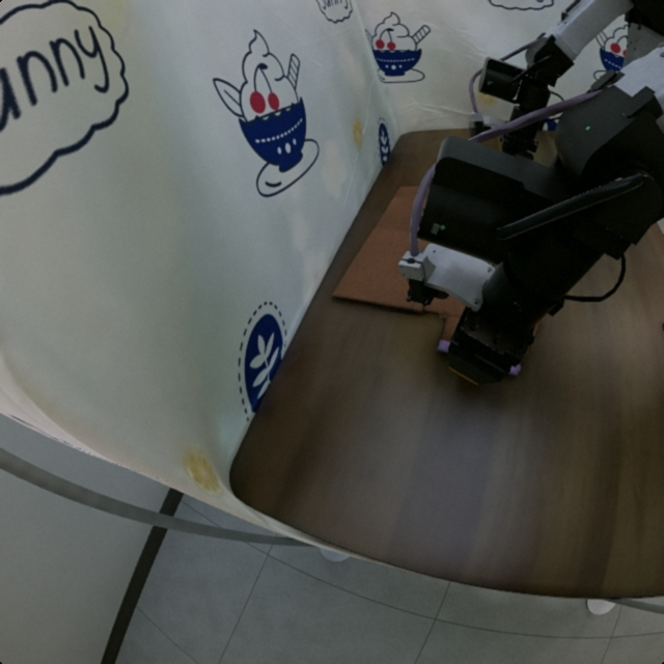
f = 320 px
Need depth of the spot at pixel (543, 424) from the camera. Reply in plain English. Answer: The spot at pixel (543, 424) sits about 0.275 metres away.
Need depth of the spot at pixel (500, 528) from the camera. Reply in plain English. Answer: The spot at pixel (500, 528) sits about 0.233 metres away.
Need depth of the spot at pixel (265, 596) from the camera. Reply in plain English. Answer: The spot at pixel (265, 596) sits about 0.829 metres away.
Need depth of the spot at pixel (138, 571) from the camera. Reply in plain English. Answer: The spot at pixel (138, 571) sits about 0.917 metres away.
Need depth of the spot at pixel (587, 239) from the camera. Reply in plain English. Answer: The spot at pixel (587, 239) sits about 0.128 metres away.
